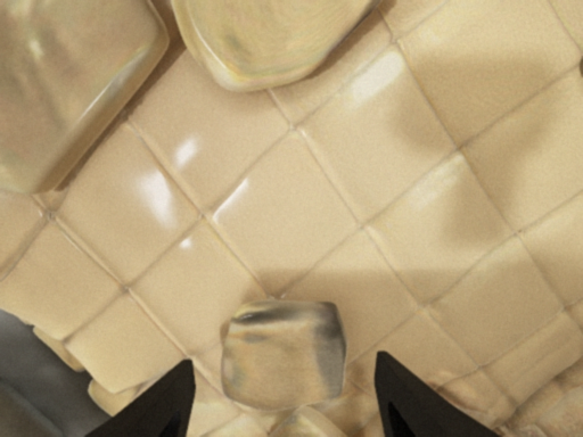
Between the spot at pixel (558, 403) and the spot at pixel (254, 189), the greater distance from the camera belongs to the spot at pixel (558, 403).
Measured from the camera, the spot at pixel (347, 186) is 4.3 inches away.
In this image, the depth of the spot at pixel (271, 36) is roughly 3.5 inches.
